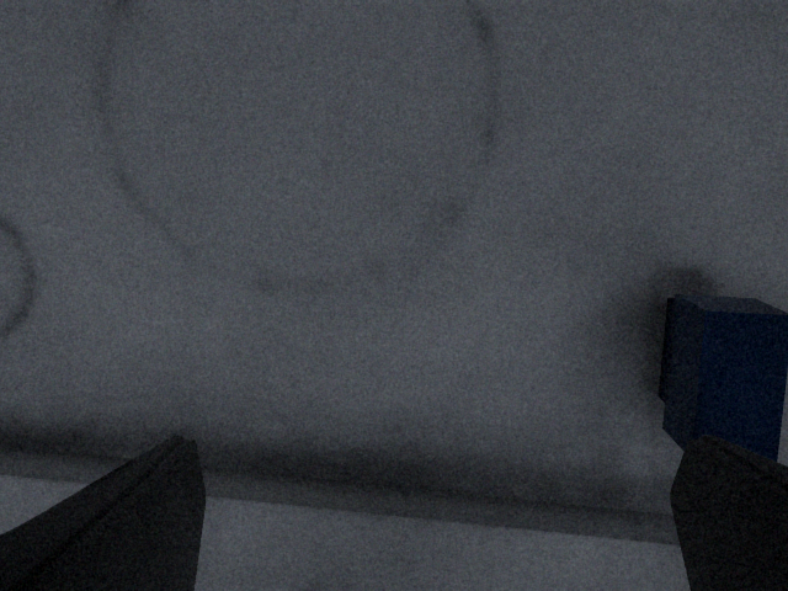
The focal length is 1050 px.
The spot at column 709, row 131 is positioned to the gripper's right.
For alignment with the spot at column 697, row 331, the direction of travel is right.
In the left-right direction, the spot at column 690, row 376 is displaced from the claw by 37mm to the right.
